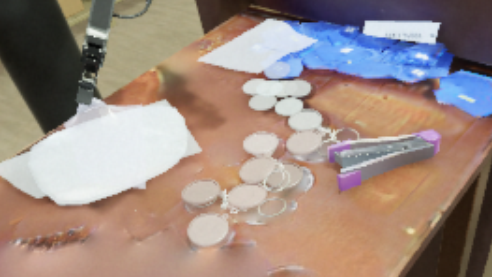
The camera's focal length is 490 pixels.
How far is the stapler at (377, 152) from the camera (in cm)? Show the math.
True size ≈ 10.9 cm
Edges: (341, 166), (435, 131)
Size in the image = sqrt((435 - 341)^2 + (166 - 131)^2) = 100 px
Distance = focal length * true size / size in the image = 490 * 10.9 / 100 = 53.4 cm
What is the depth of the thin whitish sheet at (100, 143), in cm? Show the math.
True size ≈ 9.1 cm
Edges: (71, 143), (143, 143)
Size in the image = 143 - 71 = 72 px
Distance = focal length * true size / size in the image = 490 * 9.1 / 72 = 61.9 cm
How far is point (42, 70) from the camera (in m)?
0.826
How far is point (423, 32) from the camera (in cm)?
66.7
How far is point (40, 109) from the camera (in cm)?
87.9
